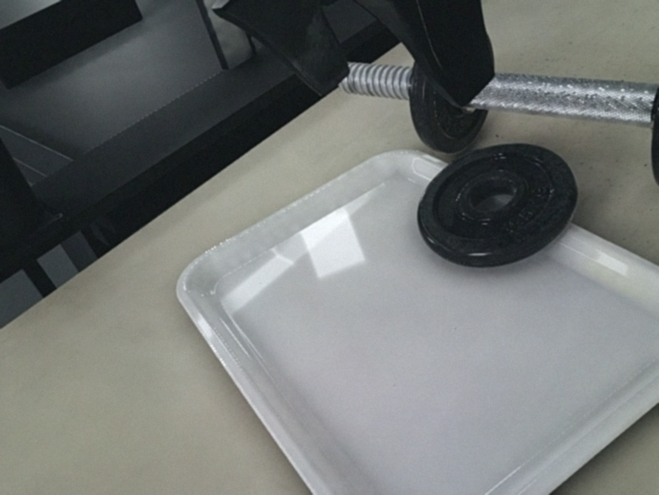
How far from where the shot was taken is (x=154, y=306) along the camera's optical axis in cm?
42.5

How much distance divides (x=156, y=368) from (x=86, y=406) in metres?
0.044

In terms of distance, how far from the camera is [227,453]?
1.038ft

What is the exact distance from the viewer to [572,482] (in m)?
0.259

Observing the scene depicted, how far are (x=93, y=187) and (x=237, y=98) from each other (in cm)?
15.1

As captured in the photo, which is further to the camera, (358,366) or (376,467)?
(358,366)

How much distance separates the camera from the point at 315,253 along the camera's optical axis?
16.34 inches

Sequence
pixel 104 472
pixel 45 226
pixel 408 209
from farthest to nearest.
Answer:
pixel 45 226 → pixel 408 209 → pixel 104 472

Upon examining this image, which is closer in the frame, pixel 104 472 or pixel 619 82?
pixel 104 472

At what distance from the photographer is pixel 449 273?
1.204 ft

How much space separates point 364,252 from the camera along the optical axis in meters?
0.403

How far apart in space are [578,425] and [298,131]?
1.222 ft

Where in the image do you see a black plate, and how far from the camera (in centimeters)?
(456, 243), 36.1 centimeters

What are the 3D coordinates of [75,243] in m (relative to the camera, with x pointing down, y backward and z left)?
(-0.007, -1.109, 0.442)

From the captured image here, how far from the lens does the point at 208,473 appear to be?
31.0 cm

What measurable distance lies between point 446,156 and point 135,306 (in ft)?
0.806

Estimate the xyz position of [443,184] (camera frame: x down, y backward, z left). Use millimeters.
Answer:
(-40, -401, -71)

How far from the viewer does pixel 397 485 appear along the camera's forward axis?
273mm
